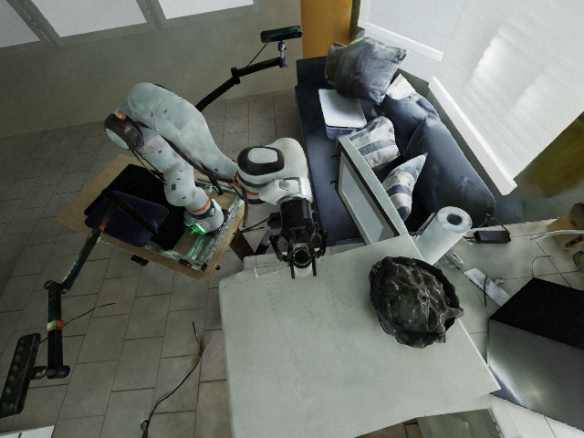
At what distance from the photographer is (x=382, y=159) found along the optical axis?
161.1 cm

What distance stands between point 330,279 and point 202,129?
50.3cm

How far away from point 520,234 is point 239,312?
108.4 centimetres

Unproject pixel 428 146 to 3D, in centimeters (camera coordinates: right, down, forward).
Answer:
(80.6, -42.8, 142.2)

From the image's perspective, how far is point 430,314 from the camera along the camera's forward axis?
0.47 meters

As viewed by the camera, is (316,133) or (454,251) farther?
(316,133)

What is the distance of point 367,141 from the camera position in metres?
1.67

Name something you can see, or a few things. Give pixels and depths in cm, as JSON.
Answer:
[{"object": "black power adapter", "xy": [505, 238], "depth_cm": 90.0}, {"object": "paper towel roll", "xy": [433, 240], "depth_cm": 73.9}, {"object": "black bowl", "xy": [422, 293], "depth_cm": 48.6}, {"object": "plastic storage bin", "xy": [334, 133], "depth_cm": 194.3}, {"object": "gray pillow", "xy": [378, 62], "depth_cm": 153.5}]

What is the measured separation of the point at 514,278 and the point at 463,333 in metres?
0.54

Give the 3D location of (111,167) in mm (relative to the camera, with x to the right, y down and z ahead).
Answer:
(-1273, -364, 1702)

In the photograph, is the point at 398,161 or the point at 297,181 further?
the point at 398,161

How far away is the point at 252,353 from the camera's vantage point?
1.753 feet

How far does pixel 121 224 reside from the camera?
44.70 inches

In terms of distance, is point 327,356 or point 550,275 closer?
point 327,356

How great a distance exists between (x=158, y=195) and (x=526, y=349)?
160.8cm

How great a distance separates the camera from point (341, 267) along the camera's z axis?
2.022 feet

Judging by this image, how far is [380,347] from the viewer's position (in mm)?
517

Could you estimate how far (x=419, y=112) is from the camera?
5.284 ft
